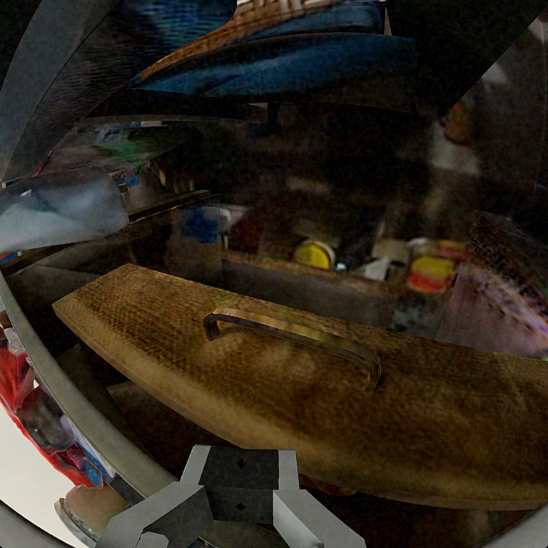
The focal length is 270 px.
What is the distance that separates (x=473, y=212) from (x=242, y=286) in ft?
2.713

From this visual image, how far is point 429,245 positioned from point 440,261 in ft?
0.190

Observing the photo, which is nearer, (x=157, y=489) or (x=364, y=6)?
(x=157, y=489)

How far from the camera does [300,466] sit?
0.342ft

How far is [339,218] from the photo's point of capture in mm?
739

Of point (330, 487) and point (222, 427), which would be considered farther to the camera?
point (330, 487)

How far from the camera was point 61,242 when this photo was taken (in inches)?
15.69

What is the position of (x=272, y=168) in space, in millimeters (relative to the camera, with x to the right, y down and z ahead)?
(-3, -322, 764)

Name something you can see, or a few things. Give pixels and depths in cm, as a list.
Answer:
- packet (95, 472): 25.2 cm

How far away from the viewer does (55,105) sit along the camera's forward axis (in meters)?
0.085

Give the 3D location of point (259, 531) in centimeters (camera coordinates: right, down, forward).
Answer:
(-0.6, 10.0, 6.9)

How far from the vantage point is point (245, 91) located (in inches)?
9.96

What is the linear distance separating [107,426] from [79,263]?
52.8 cm

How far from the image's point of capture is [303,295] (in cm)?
90.7

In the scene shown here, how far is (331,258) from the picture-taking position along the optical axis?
80.3 centimetres

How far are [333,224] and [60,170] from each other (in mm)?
833

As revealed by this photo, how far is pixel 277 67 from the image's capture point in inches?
8.50

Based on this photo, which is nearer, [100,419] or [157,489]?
[157,489]
